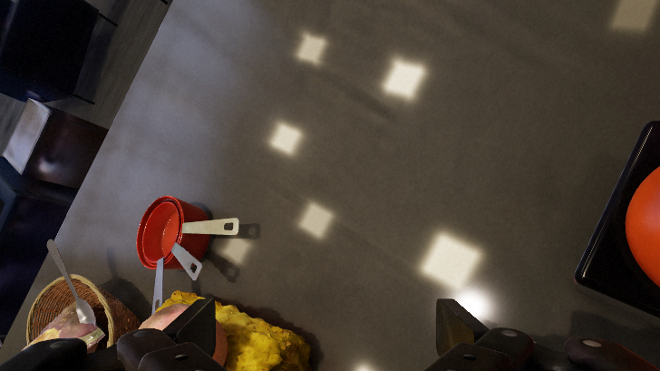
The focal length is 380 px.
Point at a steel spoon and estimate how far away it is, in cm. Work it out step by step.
Location: (83, 315)
Endpoints: (53, 240), (89, 323)
Size in pixels = sqrt((89 - 53)^2 + (323 - 240)^2) = 90 px
Real size ≈ 12.9 cm
Distance from the camera = focal length * real size / size in pixels = 380 * 12.9 / 90 = 54.5 cm
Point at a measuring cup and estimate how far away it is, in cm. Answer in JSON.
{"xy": [160, 229], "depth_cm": 51.2}
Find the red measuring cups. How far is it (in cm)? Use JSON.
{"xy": [190, 236], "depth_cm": 45.9}
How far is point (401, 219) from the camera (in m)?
0.355
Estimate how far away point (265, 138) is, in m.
0.478
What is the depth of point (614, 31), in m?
0.296
